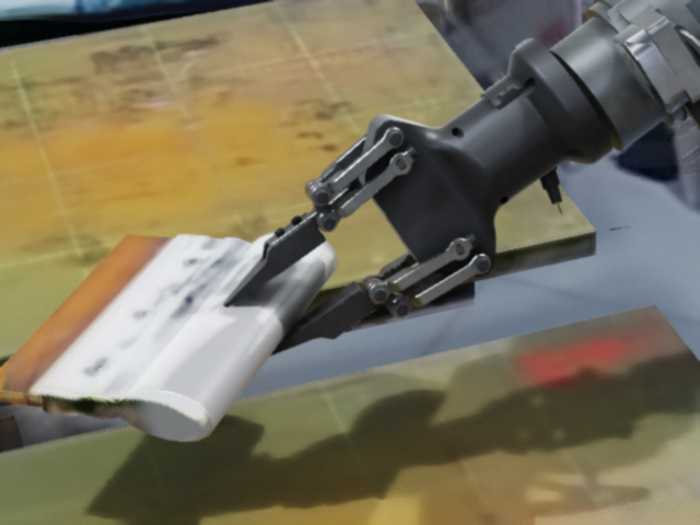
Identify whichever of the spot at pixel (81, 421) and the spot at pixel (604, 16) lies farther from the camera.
The spot at pixel (81, 421).
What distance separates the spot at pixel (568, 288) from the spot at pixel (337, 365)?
36.1 centimeters.
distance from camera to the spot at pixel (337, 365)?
268.2 centimeters.
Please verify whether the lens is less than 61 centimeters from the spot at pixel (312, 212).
No.
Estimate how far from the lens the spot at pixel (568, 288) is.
280.3 centimeters.
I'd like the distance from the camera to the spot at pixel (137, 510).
101.3 centimeters.
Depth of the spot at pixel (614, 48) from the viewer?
96.1 centimeters.
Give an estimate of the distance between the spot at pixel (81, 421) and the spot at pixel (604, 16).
174.6 centimeters.
